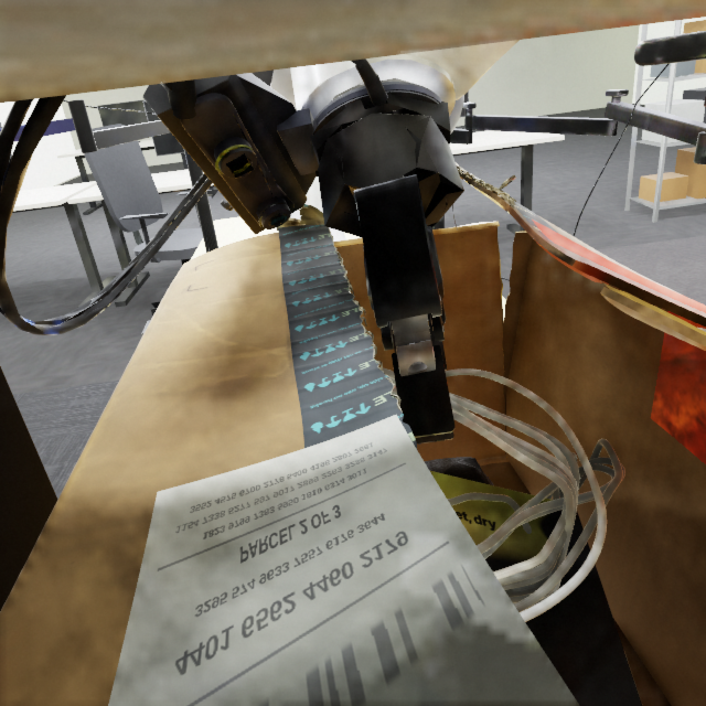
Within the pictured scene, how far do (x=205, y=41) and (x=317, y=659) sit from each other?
10.5 centimetres

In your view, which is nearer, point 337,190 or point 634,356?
point 337,190

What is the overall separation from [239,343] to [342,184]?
9.3 centimetres

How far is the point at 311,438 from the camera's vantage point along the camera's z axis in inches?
7.66

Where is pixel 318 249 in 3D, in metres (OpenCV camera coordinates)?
(-0.023, -0.069, 0.383)

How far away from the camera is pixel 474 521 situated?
267mm

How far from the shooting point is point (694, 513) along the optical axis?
0.282 meters

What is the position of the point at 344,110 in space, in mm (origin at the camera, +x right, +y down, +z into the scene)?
(-4, -121, 286)

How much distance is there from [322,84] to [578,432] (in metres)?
0.273

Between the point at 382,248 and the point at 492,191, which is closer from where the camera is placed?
the point at 382,248

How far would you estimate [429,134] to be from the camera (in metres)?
0.282

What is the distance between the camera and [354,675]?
0.104 m

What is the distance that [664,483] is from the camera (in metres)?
0.303

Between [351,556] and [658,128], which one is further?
[658,128]

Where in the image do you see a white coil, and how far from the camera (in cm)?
(522, 581), 21.4 cm

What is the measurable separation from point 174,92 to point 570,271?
0.268 m

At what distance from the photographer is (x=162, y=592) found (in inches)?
5.44

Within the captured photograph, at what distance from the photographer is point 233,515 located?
162 millimetres
